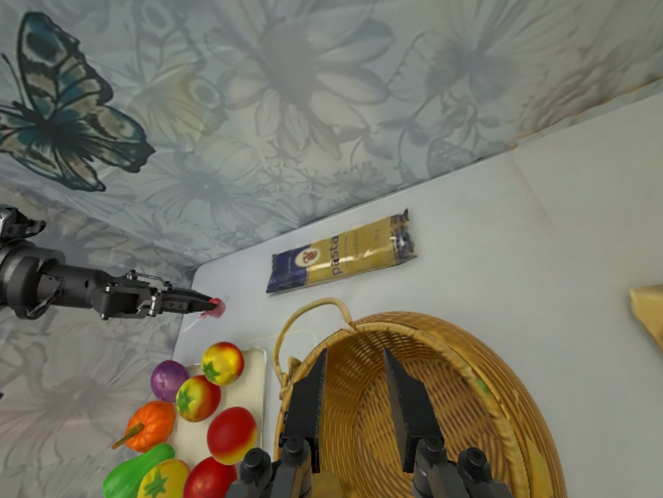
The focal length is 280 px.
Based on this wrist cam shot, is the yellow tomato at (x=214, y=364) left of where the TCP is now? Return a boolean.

True

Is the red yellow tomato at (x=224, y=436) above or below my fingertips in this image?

In the image, the red yellow tomato at (x=224, y=436) is below the fingertips.

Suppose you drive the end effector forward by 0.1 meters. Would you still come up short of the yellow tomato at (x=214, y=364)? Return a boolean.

True

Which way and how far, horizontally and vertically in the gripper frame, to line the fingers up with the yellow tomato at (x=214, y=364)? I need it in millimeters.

To center the yellow tomato at (x=214, y=364) on the tool axis, the gripper moves 215 millimeters left and 210 millimeters down.

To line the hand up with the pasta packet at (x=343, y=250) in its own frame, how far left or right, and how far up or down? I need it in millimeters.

The in-plane displacement from the gripper axis to the pasta packet at (x=343, y=250) amounts to 6 millimeters left and 40 millimeters down.

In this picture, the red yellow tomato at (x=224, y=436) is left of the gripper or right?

The red yellow tomato at (x=224, y=436) is positioned to the gripper's left.

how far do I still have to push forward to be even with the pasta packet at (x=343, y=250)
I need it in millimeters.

Depth-wise, along the approach, the pasta packet at (x=343, y=250) lies in front of the fingers by 302 millimeters.

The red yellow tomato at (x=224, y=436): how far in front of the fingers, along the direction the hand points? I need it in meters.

The approach-axis offset between the TCP and the red yellow tomato at (x=224, y=436) is 0.132 meters.

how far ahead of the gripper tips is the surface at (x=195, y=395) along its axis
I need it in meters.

For the fingertips to be even with the surface at (x=195, y=395), the arm must advance 0.211 meters.

